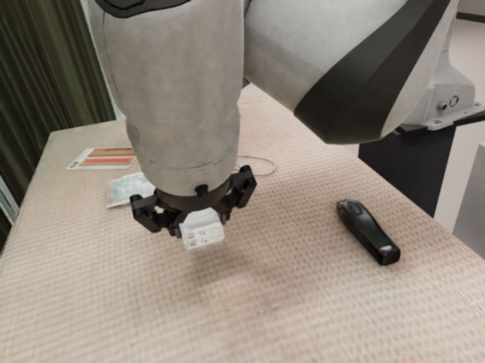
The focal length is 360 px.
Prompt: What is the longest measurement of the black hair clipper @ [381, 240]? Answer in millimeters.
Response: Estimated 114 millimetres.

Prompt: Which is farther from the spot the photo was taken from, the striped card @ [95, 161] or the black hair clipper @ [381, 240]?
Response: The striped card is further.

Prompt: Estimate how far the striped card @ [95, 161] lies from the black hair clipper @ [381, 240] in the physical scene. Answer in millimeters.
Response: I get 586 millimetres.

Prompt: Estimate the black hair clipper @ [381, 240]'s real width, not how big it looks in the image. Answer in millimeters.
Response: I'd say 36 millimetres.

